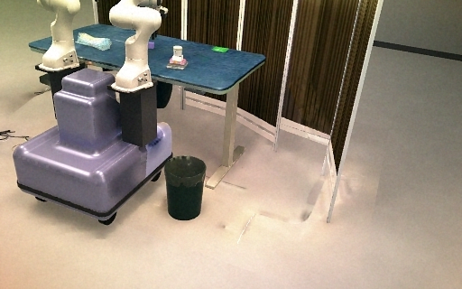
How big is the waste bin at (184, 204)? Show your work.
Actual size ≈ 37.3 cm
Edge pixels: (185, 155), (185, 220)
Apparent size = 220 - 155 = 65 px
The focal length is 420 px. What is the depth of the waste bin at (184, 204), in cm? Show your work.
Distance from the camera = focal length · actual size / apparent size = 420 · 37.3 / 65 = 241.0 cm
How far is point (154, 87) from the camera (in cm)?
225.4
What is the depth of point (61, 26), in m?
2.237
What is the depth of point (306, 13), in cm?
261.0
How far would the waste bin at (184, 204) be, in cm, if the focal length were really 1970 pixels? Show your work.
Distance from the camera = focal length · actual size / apparent size = 1970 · 37.3 / 65 = 1130.5 cm
